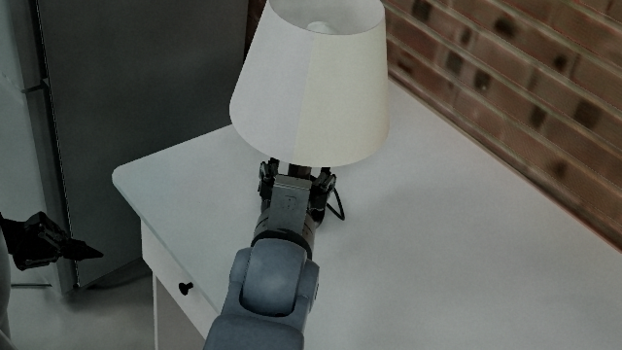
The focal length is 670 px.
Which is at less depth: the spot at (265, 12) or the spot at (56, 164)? The spot at (265, 12), I think.
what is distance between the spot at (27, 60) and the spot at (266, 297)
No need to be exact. The distance is about 0.8 meters.
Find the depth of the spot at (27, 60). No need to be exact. Roughly 1.3 meters from the viewpoint.
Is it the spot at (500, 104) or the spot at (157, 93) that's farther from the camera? That's the spot at (157, 93).
